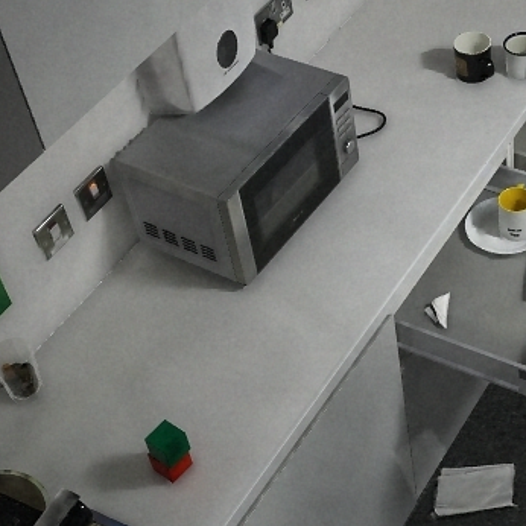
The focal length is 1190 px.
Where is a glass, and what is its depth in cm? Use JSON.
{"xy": [26, 380], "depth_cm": 224.3}
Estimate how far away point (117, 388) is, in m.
2.299
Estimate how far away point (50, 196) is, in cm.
229.2
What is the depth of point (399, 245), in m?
2.499
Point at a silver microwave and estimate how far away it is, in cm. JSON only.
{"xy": [288, 148], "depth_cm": 239.8}
